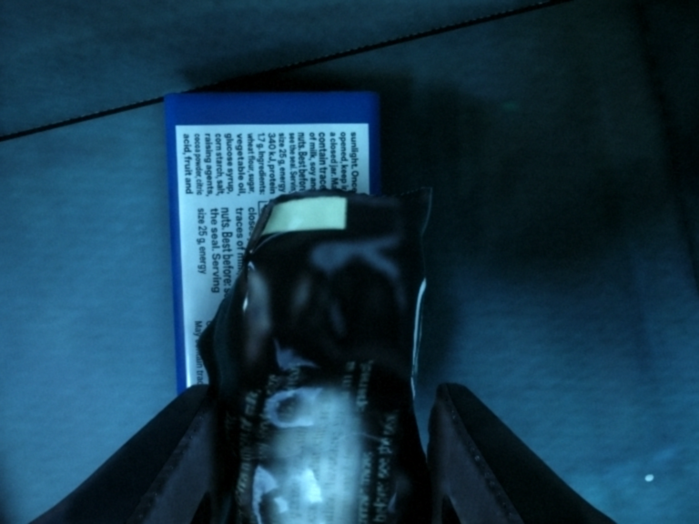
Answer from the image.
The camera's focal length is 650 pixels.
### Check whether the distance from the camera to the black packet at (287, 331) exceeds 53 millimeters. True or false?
true

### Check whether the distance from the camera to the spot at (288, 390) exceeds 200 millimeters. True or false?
false

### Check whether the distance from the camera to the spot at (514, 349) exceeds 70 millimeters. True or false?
true

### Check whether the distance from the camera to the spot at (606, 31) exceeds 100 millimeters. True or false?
true

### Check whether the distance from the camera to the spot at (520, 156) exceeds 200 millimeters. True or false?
false

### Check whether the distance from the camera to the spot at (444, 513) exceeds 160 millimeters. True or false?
false

